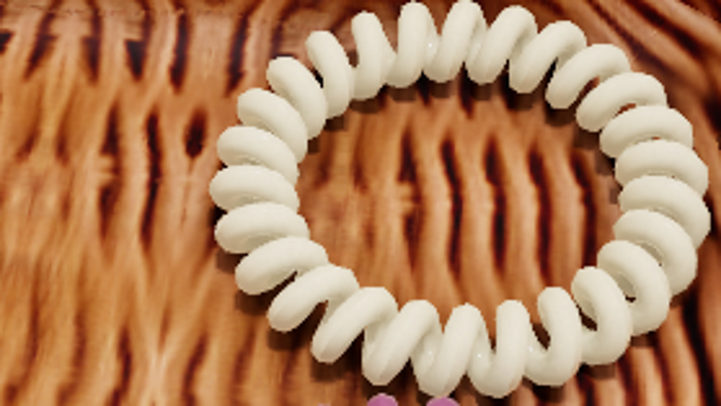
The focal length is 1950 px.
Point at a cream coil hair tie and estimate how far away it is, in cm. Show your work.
Position in the image: (251, 164)
Edges: (211, 199), (702, 199)
Size in pixels = 702 - 211 = 491 px
True size: about 5.5 cm
Depth = focal length * true size / size in pixels = 1950 * 5.5 / 491 = 21.8 cm
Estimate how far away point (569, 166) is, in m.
0.233
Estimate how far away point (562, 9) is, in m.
0.244
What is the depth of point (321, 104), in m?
0.230
